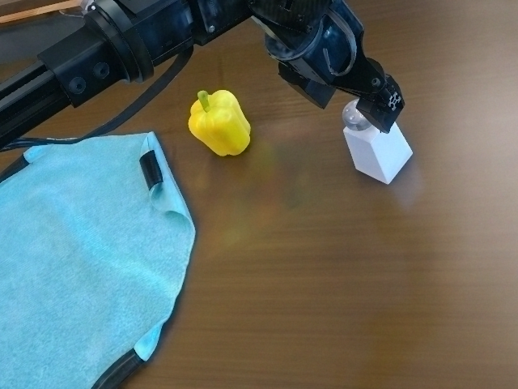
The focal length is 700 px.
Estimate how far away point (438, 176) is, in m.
0.556
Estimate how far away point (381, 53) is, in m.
0.645
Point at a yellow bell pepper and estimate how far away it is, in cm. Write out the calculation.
Position in the image: (207, 115)
Endpoints: (219, 90), (219, 154)
Size in the image = 154 - 90 = 64 px
True size ~ 6.1 cm
Depth = focal length * true size / size in the image = 700 * 6.1 / 64 = 66.7 cm
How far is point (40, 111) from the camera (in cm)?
34.9
